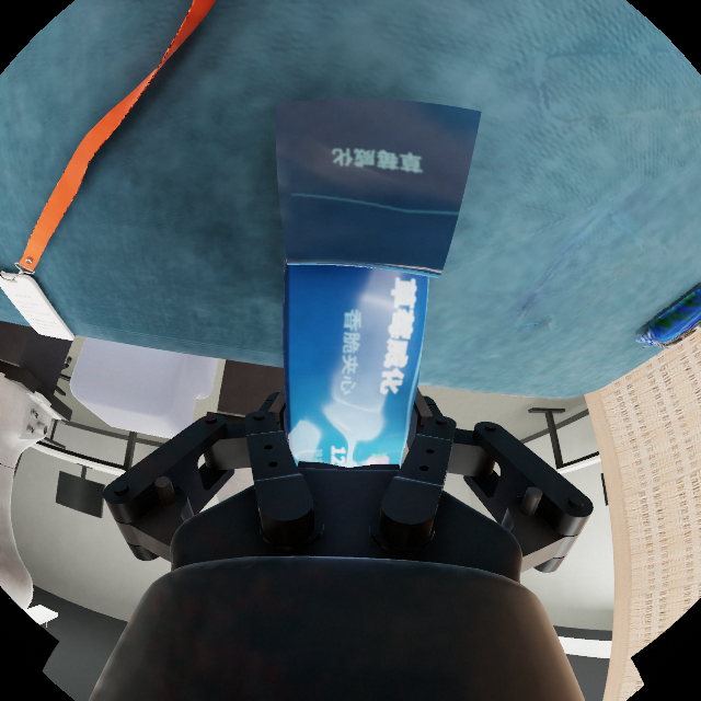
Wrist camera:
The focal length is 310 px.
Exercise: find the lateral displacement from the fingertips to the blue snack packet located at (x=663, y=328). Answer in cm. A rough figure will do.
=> right by 32cm
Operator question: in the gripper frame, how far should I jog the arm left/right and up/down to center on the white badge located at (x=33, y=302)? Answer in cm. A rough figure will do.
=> left by 27cm and up by 7cm
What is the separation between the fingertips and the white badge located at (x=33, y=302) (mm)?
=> 283mm
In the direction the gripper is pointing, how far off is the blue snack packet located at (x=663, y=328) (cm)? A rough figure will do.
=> 6cm
